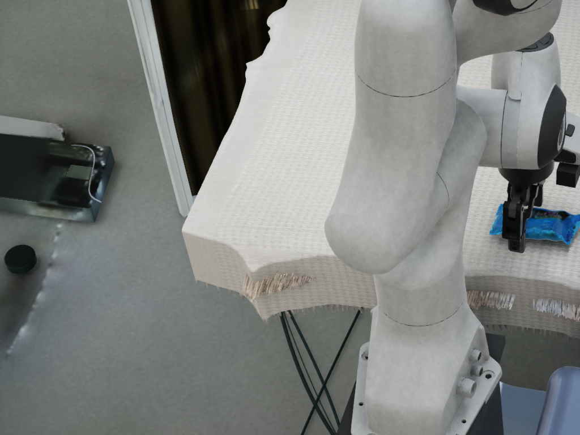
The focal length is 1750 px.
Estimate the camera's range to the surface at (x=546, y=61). roughly 2.1 m
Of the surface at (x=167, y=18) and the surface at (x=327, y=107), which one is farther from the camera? the surface at (x=167, y=18)
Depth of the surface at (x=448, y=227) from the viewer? roughly 2.1 m
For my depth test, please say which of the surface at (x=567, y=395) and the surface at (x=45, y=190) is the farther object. the surface at (x=45, y=190)
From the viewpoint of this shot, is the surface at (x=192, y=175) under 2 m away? nope
